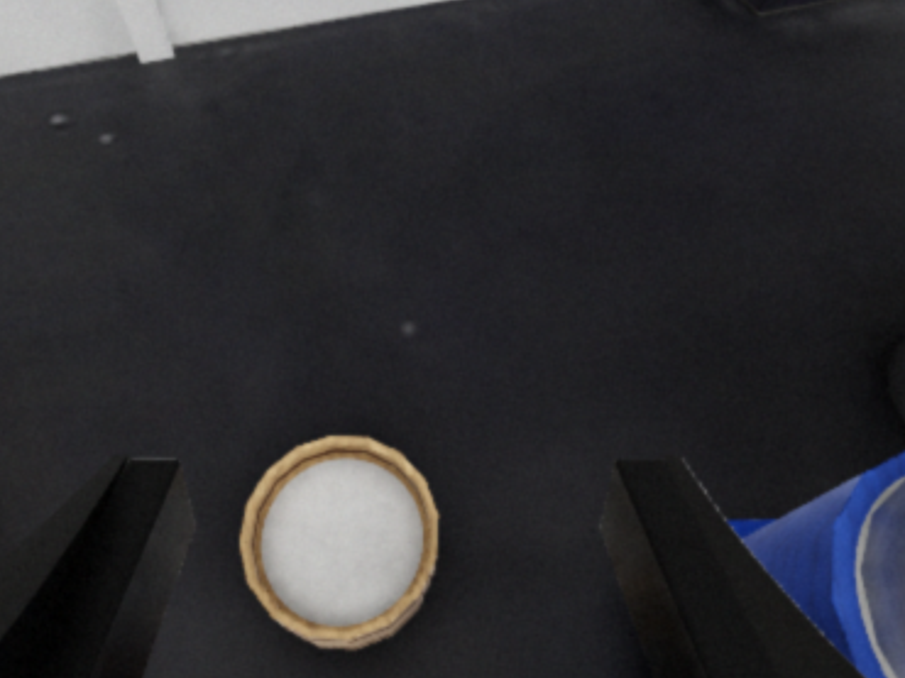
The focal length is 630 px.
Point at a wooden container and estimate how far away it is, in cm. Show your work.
Position in the image: (343, 515)
Opposite edges: (239, 542), (437, 542)
Size in the image = 437 - 239 = 198 px
Real size ≈ 7.2 cm
Distance = focal length * real size / size in the image = 630 * 7.2 / 198 = 22.9 cm
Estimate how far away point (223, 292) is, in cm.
33.8
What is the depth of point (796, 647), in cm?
8.8
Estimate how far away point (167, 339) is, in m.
0.32
